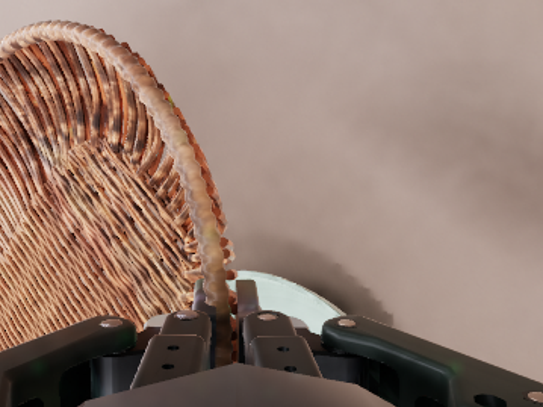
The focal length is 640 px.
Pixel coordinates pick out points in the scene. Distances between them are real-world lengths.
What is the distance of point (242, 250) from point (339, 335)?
0.846 feet

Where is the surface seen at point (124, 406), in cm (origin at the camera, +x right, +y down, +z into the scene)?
(-1.6, 2.2, 6.9)

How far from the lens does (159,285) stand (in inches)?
9.30

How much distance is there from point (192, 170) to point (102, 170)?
7.9cm

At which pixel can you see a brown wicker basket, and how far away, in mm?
(49, 90), 252 mm

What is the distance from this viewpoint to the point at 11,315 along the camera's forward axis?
0.294 metres

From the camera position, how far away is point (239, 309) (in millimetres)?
176

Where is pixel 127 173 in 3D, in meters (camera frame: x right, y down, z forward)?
(-0.054, -0.011, 0.238)

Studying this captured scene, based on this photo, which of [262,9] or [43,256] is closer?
[43,256]

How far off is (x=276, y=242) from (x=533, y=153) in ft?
0.512

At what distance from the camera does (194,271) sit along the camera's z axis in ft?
0.732

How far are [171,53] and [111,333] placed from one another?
1.014 ft

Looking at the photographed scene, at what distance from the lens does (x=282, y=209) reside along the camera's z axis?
38.5 cm

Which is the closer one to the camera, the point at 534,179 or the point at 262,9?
the point at 534,179

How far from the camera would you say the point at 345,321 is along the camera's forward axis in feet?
0.516

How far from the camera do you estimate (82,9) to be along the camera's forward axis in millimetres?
481

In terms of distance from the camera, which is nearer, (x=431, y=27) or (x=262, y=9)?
(x=431, y=27)

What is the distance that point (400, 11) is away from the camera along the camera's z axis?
322 mm
